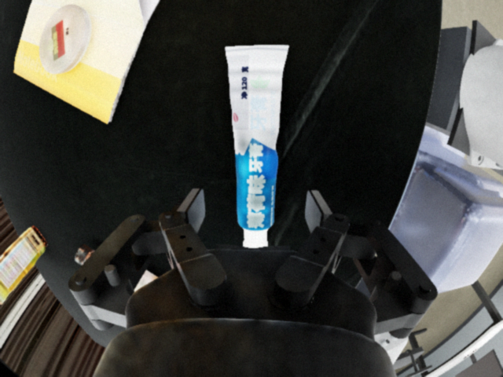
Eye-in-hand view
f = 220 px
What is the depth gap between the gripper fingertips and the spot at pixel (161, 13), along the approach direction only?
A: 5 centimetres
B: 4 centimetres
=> A
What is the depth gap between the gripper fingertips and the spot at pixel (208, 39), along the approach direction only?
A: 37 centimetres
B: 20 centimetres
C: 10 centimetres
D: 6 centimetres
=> D
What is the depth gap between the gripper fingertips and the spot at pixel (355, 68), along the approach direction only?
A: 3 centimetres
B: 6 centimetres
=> B
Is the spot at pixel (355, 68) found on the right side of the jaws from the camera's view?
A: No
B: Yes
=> B
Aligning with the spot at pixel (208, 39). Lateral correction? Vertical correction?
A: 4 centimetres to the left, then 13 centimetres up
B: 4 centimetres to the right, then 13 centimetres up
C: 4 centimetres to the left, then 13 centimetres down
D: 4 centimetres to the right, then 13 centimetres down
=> A
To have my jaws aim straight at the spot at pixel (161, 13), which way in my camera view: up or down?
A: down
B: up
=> B
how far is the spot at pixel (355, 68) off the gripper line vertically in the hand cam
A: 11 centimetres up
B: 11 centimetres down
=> A
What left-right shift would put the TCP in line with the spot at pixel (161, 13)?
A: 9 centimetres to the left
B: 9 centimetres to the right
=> A
